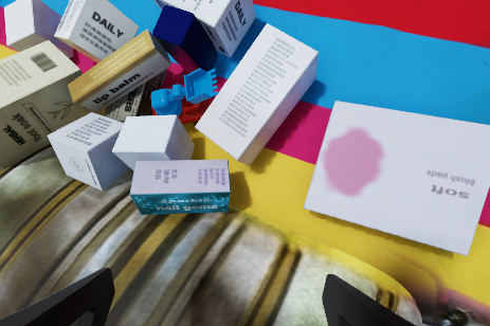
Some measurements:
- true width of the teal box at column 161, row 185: 4.0 cm
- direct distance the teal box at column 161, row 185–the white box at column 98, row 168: 5.8 cm
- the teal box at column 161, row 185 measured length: 6.6 cm
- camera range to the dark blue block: 16.9 cm
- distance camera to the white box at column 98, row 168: 18.6 cm
